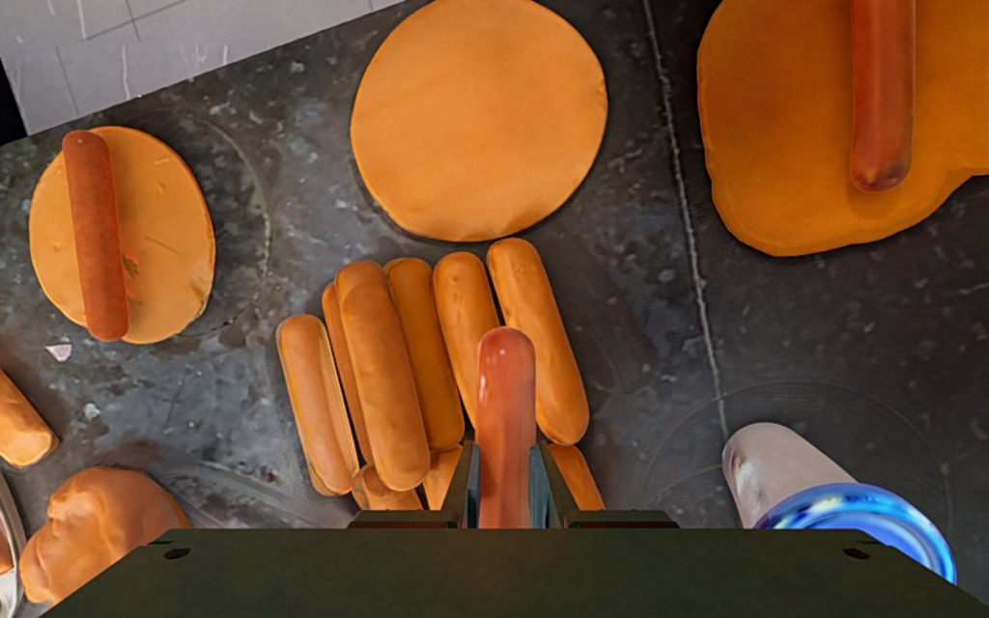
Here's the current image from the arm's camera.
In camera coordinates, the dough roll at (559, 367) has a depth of 0.270 m.
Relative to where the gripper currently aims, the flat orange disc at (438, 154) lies 0.036 m left and 0.152 m up.
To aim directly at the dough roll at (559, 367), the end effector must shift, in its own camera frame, up.
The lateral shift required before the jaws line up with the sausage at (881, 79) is 0.170 m right.
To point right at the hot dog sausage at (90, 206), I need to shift 0.257 m left and 0.127 m up.
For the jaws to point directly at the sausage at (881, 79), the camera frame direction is up.
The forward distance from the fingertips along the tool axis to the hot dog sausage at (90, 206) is 0.109 m.
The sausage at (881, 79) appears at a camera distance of 0.219 m.
